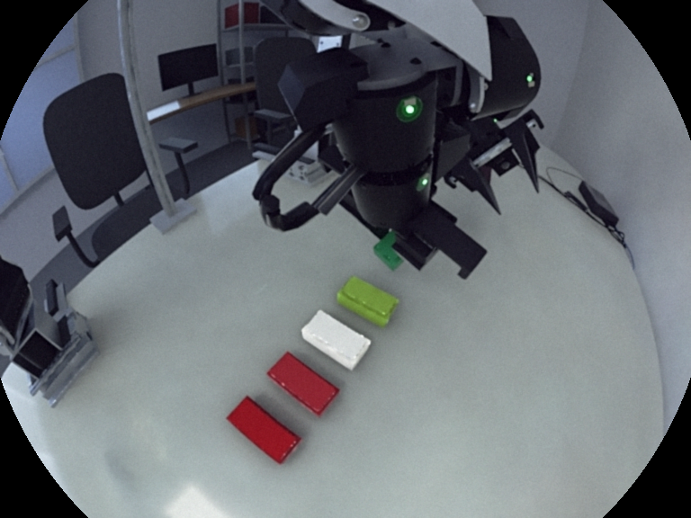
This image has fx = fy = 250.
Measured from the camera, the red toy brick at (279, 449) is 16.0 cm away.
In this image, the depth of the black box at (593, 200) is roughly 57.3 cm.
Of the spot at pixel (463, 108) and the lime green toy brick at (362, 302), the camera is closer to the spot at pixel (463, 108).
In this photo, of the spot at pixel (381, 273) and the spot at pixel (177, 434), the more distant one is the spot at pixel (381, 273).
